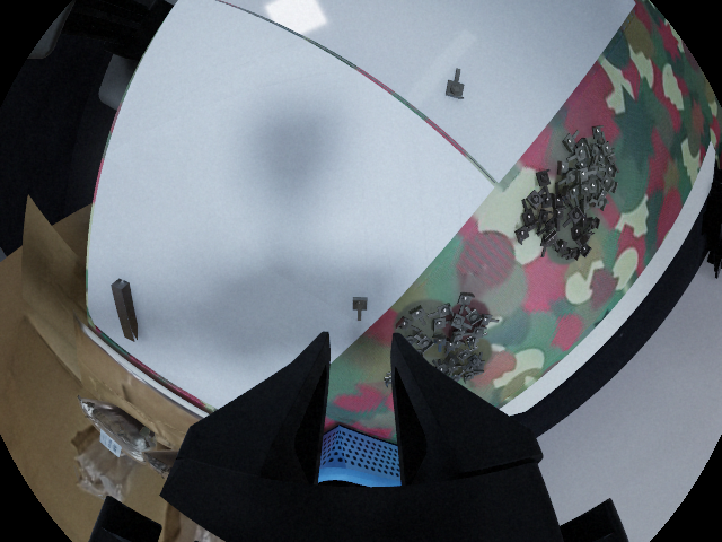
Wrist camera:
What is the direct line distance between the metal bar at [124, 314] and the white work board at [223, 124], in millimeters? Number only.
156
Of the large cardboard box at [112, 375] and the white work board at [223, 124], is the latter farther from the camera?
no
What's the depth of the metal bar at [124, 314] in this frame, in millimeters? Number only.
148
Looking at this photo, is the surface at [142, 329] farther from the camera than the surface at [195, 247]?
yes
